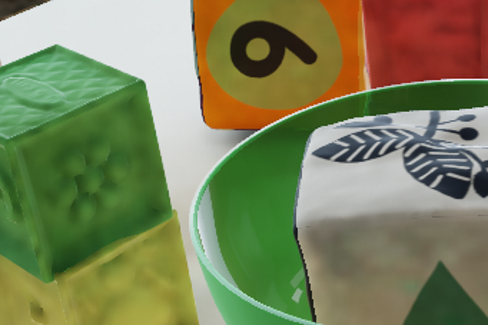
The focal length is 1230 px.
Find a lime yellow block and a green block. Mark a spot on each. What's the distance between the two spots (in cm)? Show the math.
Lime yellow block: pixel (76, 315), depth ≈ 42.1 cm
Green block: pixel (33, 135), depth ≈ 38.4 cm
Offset in the image plane ≈ 5.7 cm
Depth offset = 42.1 − 38.4 = 3.7 cm
Straight-line distance = √(offset in the image plane² + depth offset²) = √(5.7² + 3.7²) = 6.8 cm
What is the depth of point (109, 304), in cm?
43.2
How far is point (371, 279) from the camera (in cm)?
34.3
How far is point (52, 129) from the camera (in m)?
0.39
